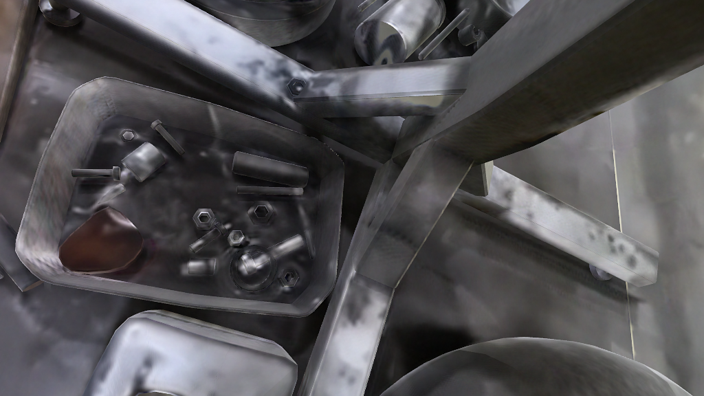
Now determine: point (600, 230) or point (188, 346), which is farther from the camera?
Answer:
point (600, 230)
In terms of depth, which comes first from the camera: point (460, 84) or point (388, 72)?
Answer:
point (460, 84)
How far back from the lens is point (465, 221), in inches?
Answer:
~14.4 inches
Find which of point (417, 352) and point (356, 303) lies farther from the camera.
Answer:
point (417, 352)
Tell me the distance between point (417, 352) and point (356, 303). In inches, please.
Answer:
~3.9 inches
